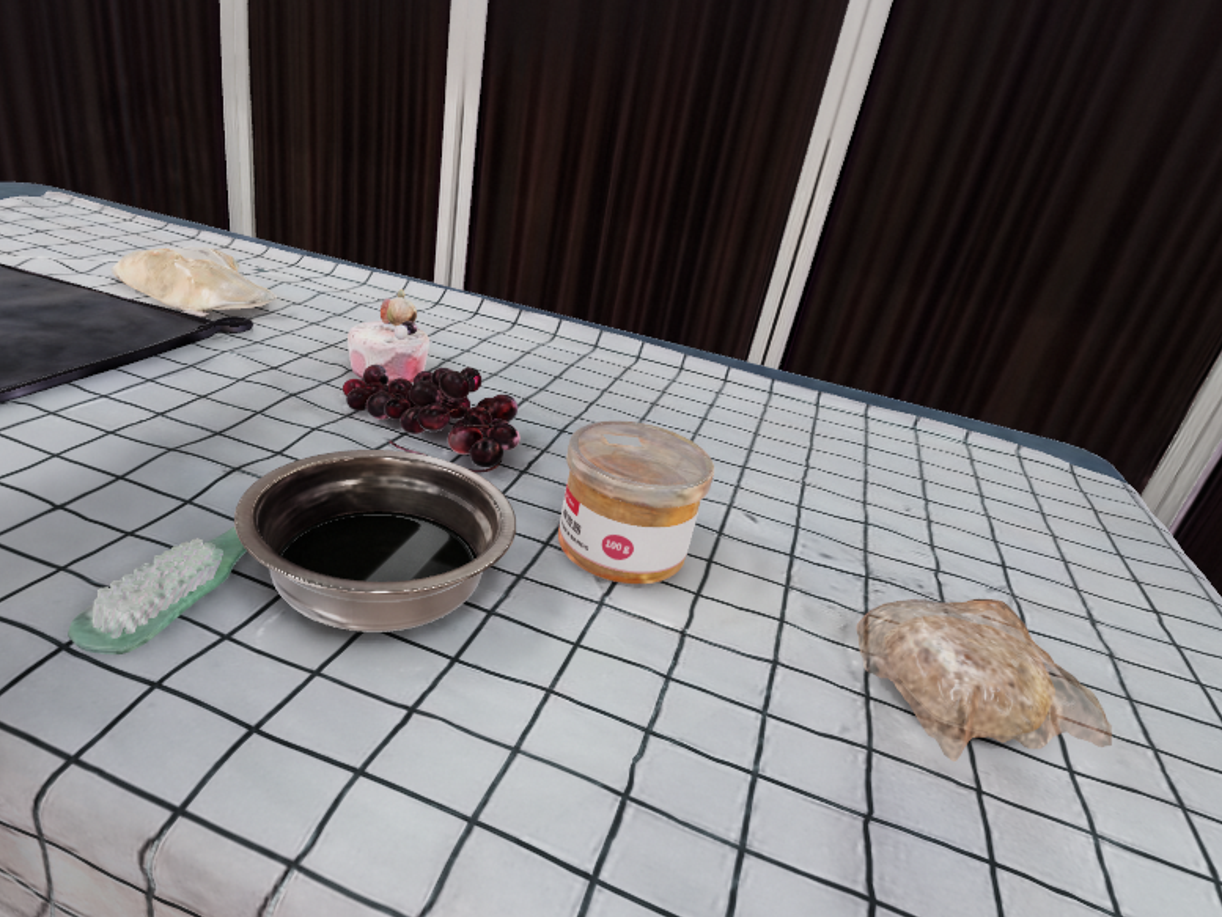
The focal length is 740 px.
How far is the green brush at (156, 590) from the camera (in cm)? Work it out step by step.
Real size: about 3.0 cm
Edges: (142, 566), (174, 621)
Size in pixels = sqrt((174 - 142)^2 + (621 - 566)^2) = 64 px
Depth = focal length * real size / size in pixels = 740 * 3.0 / 64 = 34.7 cm
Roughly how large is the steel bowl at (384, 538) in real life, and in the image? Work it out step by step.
Real size: about 12.3 cm
Edges: (239, 541), (512, 541)
Size in pixels = 512 - 239 = 273 px
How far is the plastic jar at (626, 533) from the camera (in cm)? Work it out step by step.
Real size: about 7.7 cm
Edges: (560, 518), (688, 548)
Size in pixels = sqrt((688 - 560)^2 + (548 - 518)^2) = 131 px
Depth = focal length * real size / size in pixels = 740 * 7.7 / 131 = 43.5 cm
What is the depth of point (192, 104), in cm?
126.2
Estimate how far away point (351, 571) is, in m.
0.378
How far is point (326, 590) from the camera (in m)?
0.326
